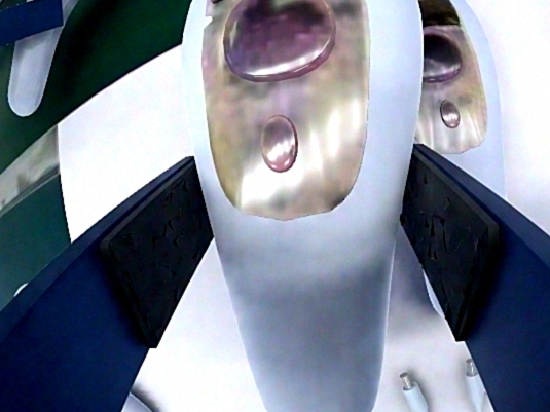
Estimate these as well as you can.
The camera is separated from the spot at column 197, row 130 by 0.08m.
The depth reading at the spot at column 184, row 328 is 0.21m.
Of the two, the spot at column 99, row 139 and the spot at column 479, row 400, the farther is the spot at column 99, row 139.
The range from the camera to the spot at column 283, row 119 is 0.06m.
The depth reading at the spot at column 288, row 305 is 0.07m.
